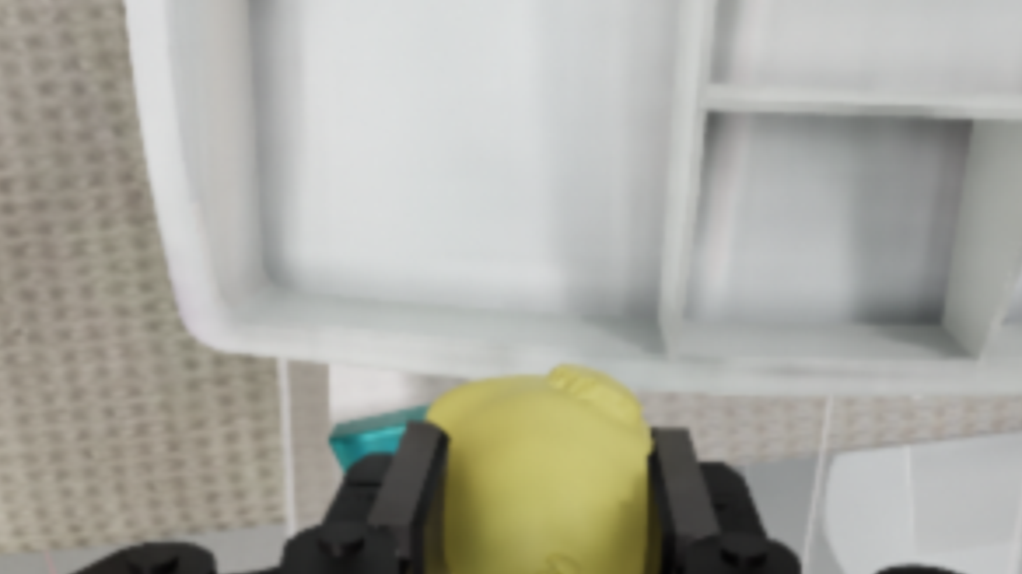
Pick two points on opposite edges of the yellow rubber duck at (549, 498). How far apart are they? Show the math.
True size ≈ 2.6 cm
Edge pixels: (445, 511), (646, 486)
Apparent size = √((646 - 445)² + (511 - 486)²) = 203 px
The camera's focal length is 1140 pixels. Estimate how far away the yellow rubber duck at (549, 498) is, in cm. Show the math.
Distance = focal length · true size / apparent size = 1140 · 2.6 / 203 = 14.6 cm
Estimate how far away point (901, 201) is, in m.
0.23
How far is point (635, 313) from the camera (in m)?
0.23
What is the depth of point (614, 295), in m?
0.23
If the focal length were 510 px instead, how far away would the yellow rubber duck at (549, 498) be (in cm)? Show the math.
Distance = focal length · true size / apparent size = 510 · 2.6 / 203 = 6.5 cm
